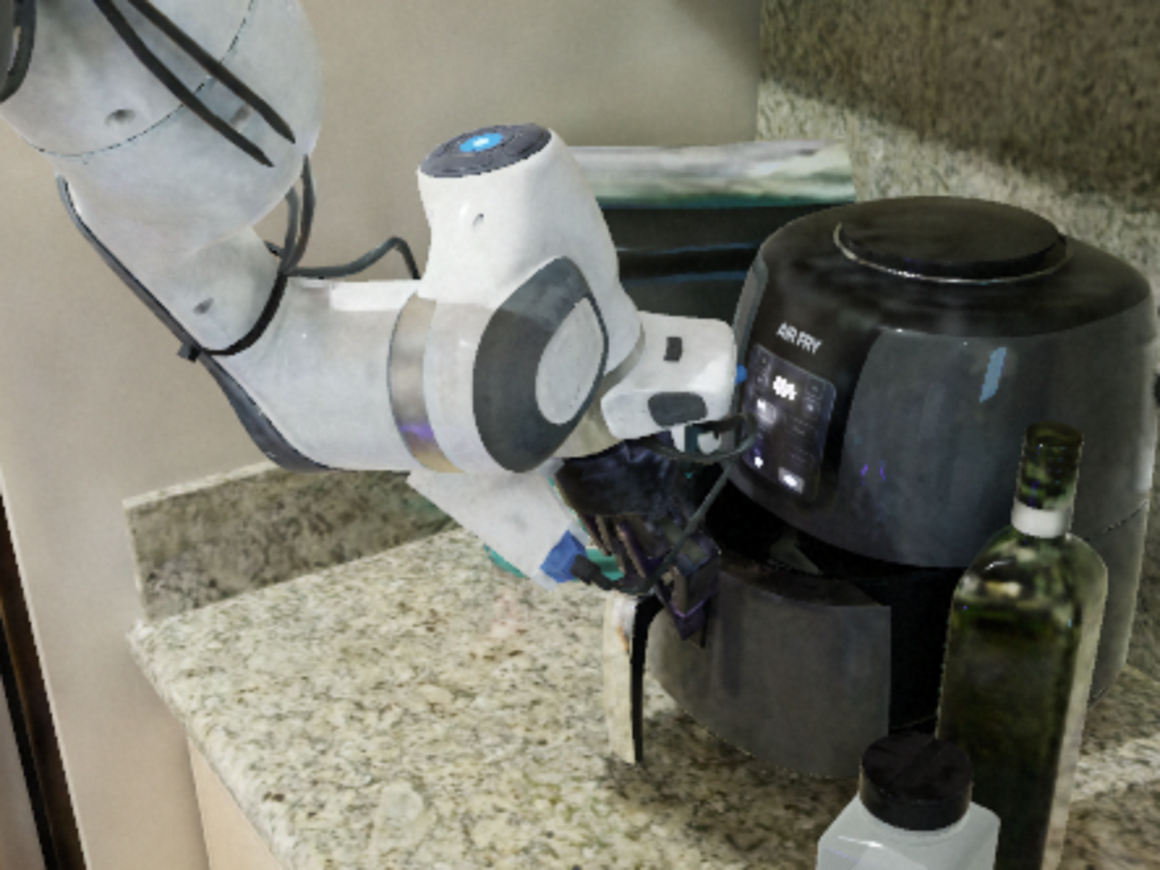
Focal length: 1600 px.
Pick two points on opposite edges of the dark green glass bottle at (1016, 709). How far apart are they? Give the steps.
Actual size ≈ 8.7 cm
Opposite edges: (938, 696), (1083, 721)
Size in pixels = √((1083 − 938)² + (721 − 696)²) = 147 px
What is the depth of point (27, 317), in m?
1.102
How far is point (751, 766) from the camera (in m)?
1.088
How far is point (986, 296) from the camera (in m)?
0.957
